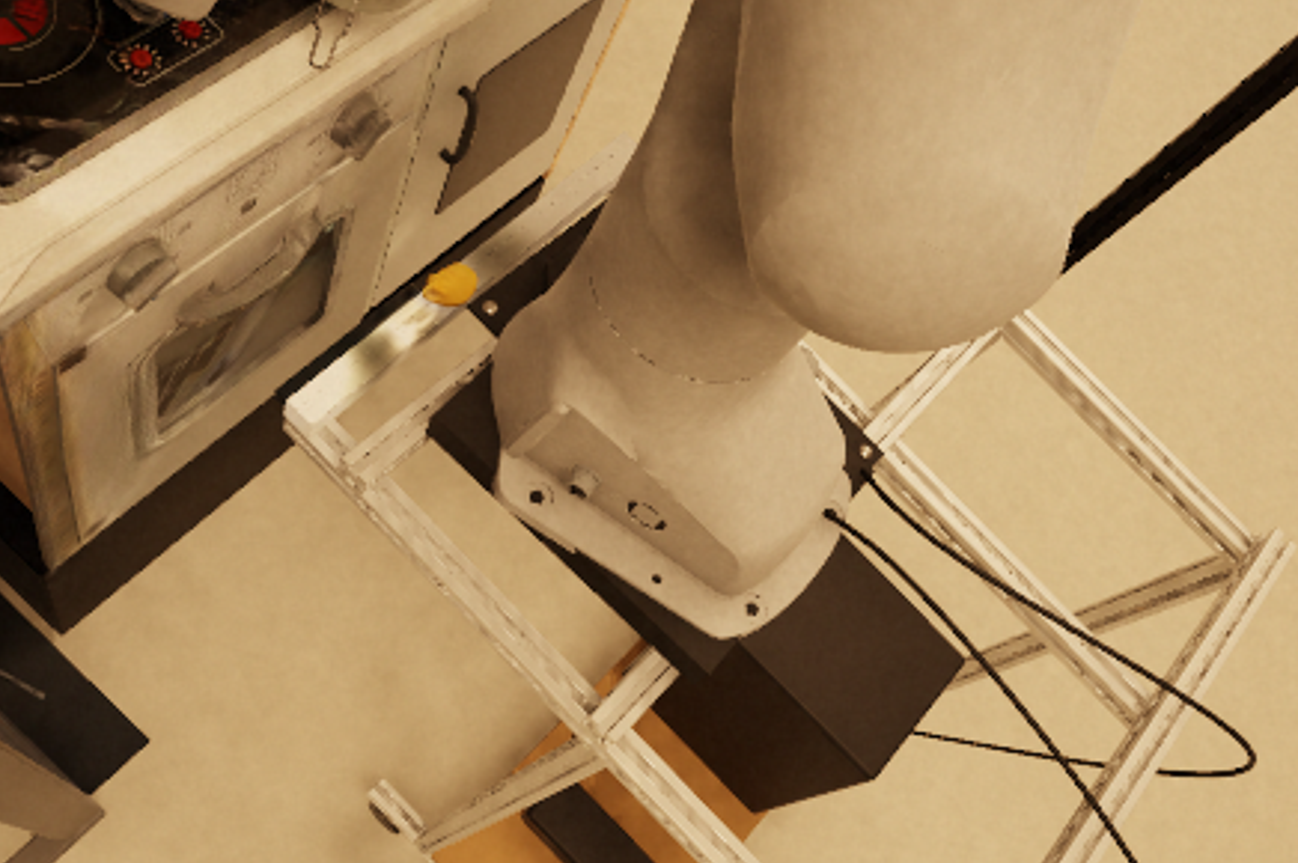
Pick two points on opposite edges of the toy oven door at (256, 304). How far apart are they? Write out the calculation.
Real size ≈ 32.6 cm
Opposite edges: (59, 460), (395, 195)
Apparent size = √((395 - 59)² + (460 - 195)²) = 428 px
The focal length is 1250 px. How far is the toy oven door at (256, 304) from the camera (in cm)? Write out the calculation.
Distance from the camera = focal length · real size / apparent size = 1250 · 32.6 / 428 = 95.2 cm
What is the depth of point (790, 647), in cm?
110.7
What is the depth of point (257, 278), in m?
0.872
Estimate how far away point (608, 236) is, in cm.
54.5
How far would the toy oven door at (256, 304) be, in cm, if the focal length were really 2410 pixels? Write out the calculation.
Distance from the camera = focal length · real size / apparent size = 2410 · 32.6 / 428 = 183.6 cm
